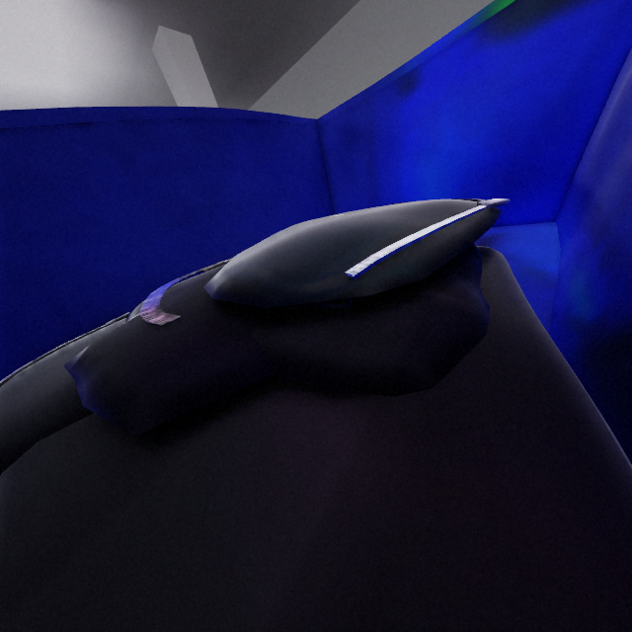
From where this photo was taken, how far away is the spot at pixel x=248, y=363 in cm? around 7.5 centimeters
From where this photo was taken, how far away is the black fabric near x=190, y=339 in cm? around 8.8 centimeters
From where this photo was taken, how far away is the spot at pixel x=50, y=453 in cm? around 7.7 centimeters
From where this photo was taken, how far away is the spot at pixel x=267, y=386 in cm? around 7.9 centimeters
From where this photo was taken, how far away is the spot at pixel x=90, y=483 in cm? around 6.2 centimeters
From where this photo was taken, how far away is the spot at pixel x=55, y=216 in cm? around 18.2 centimeters
